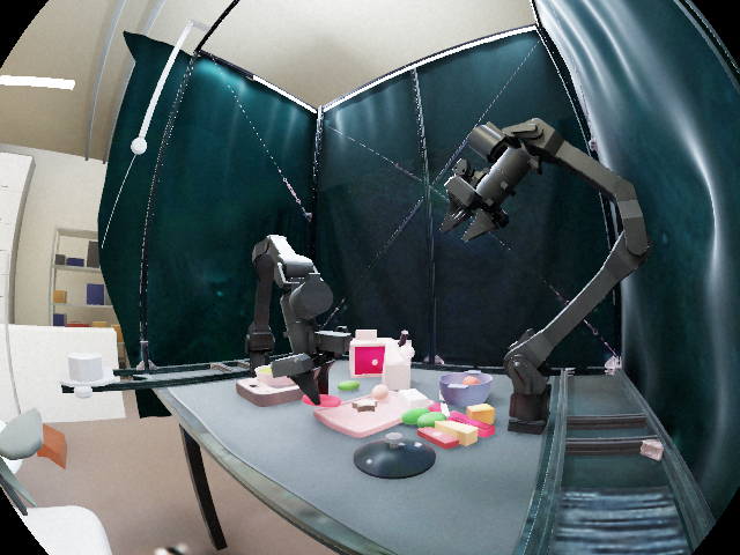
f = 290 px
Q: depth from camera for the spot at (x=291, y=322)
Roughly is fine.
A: Roughly 51 cm
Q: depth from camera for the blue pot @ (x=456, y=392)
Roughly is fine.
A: Roughly 56 cm
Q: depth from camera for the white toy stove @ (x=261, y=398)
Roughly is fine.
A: Roughly 57 cm
